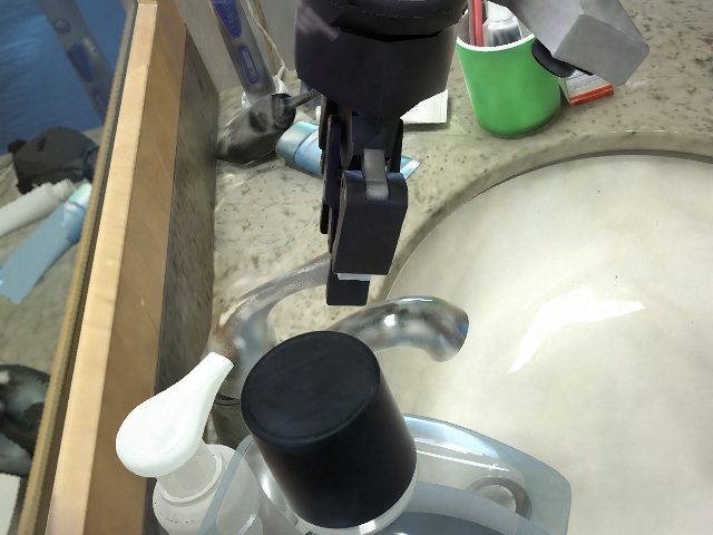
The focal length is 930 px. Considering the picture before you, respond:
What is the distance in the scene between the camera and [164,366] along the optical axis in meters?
0.562

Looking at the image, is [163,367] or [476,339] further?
[476,339]

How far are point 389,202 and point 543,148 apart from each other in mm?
362

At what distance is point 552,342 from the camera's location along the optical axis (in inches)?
29.37

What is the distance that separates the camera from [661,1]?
817 millimetres

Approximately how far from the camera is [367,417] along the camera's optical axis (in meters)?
0.245

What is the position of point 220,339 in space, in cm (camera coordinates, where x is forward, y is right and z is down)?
(52.0, -7.7, 4.0)

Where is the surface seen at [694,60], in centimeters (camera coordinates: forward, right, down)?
(74.5, 27.2, -16.6)

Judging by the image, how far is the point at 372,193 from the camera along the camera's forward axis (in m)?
0.393

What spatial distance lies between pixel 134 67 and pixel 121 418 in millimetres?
314

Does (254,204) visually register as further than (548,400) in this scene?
Yes

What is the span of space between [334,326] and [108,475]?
0.517 ft

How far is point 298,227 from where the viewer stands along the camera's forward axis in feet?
2.402

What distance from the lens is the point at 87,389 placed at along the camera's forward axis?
46.0 cm

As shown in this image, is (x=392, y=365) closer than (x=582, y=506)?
No

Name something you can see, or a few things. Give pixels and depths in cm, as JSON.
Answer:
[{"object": "electric toothbrush", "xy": [225, 15], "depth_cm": 77.7}]

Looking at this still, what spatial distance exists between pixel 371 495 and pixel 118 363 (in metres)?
0.267

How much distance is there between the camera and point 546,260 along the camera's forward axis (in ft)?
2.500
